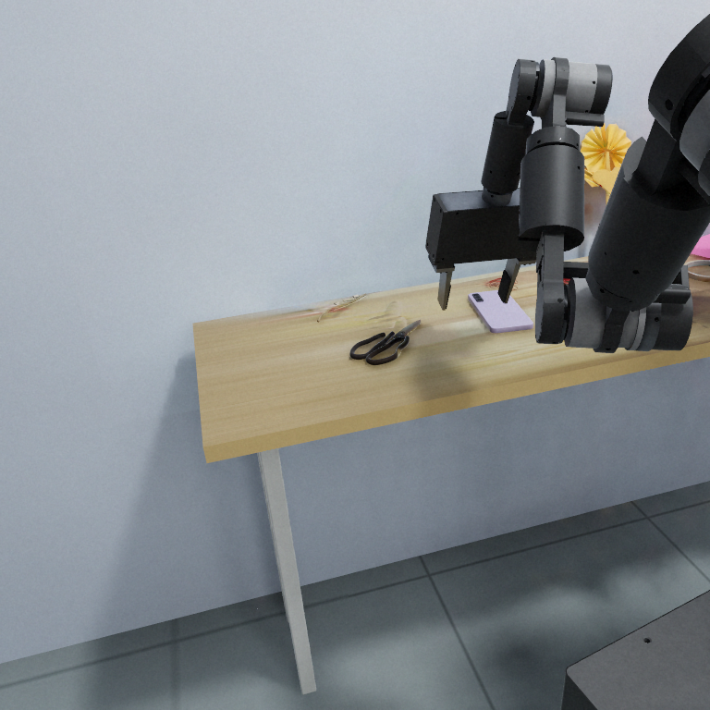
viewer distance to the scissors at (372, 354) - 948 mm
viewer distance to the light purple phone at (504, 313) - 1035 mm
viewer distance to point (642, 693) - 890 mm
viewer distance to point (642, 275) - 501 mm
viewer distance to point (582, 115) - 698 mm
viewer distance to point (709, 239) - 1288 mm
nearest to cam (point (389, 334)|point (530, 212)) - Point (530, 212)
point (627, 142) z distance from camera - 1199 mm
